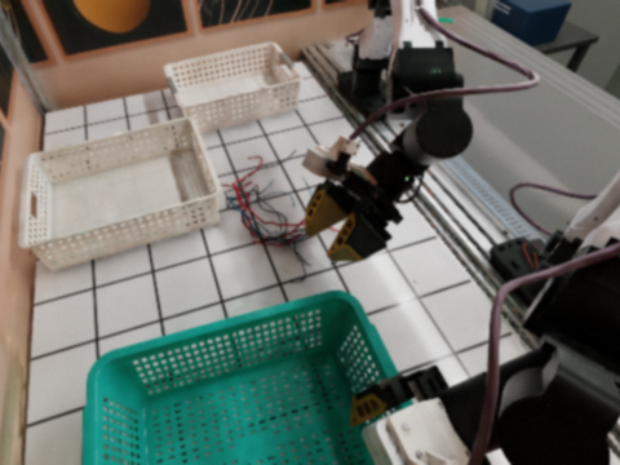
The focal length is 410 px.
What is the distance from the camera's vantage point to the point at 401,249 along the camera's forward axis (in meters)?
0.74

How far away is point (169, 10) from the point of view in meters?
1.01

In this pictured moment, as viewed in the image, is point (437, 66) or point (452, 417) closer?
point (452, 417)

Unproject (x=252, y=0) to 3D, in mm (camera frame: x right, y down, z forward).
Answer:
(-153, -610, 1077)

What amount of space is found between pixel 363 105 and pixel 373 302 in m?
0.52

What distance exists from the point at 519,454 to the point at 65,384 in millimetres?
573

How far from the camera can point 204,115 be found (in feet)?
3.00

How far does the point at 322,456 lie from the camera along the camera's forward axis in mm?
524

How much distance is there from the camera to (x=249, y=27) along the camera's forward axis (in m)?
1.12

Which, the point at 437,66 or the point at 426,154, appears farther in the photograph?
the point at 437,66

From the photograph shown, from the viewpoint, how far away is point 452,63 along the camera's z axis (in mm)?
511

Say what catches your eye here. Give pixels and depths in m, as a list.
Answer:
- green basket [116,386]: 0.502 m
- small white basket [217,107]: 0.915 m
- large white basket [181,204]: 0.686 m

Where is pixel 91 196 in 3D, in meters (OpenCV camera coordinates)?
(-0.447, -0.072, 0.806)

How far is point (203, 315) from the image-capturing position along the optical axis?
0.65 meters

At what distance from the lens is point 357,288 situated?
0.69 m

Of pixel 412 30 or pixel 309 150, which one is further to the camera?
pixel 412 30

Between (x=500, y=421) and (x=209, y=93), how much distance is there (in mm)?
998

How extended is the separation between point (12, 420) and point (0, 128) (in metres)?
0.55
